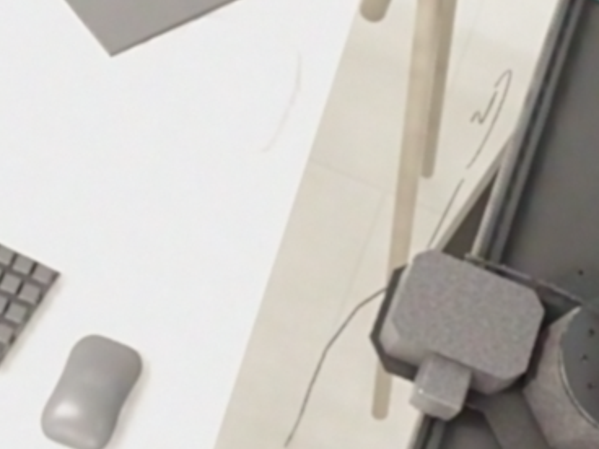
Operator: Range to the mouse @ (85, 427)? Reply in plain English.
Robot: Its depth is about 0.947 metres.
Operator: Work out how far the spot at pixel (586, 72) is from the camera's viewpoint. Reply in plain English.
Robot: Looks like 1.167 metres.
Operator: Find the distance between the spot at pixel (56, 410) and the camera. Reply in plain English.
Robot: Somewhere near 0.949 metres.
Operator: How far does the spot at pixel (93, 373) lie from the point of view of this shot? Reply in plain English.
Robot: 0.963 metres, roughly.
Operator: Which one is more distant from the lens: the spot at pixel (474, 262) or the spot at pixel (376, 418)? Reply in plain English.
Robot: the spot at pixel (376, 418)
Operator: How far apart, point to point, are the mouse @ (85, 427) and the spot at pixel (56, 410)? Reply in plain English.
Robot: It comes to 0.026 metres.
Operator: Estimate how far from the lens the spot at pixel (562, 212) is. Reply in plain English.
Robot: It's 1.102 metres away.
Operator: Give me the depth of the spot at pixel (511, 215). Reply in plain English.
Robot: 1.069 metres from the camera.
